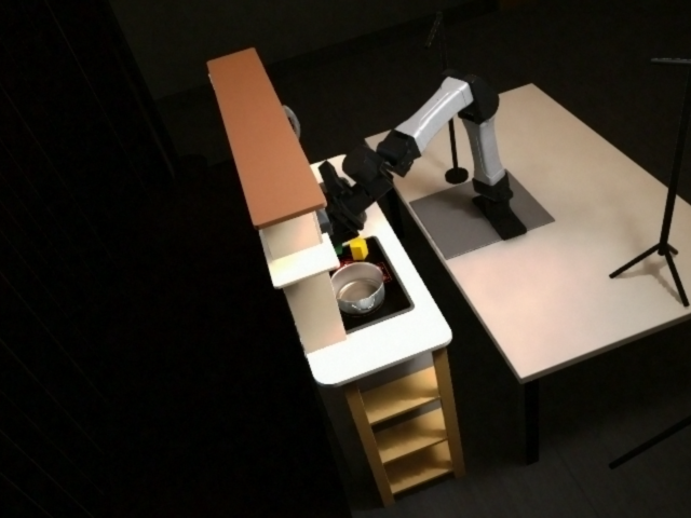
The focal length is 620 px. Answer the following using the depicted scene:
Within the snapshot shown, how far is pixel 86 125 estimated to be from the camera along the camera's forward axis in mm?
2514

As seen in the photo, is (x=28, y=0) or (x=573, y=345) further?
(x=28, y=0)

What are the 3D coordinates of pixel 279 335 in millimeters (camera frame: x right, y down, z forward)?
(-225, 259, 2112)

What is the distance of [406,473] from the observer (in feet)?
5.216

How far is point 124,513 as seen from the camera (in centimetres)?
173.2

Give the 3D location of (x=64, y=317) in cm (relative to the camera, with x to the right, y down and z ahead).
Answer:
(-88.4, 18.5, 197.4)

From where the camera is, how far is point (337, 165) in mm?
1800

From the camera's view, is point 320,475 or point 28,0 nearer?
point 320,475

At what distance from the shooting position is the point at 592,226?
1.573 m

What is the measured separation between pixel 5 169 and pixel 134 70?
0.952 m

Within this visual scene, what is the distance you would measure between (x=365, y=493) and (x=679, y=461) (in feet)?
2.612

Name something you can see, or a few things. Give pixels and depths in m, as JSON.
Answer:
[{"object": "pot", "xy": [362, 291], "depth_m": 1.384}]

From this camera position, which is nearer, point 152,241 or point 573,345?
point 573,345

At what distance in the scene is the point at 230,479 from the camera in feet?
5.703

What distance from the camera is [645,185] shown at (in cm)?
164.7

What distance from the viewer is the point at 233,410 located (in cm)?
191.5

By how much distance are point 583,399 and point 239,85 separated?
1225 millimetres

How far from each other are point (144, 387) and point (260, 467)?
0.555m
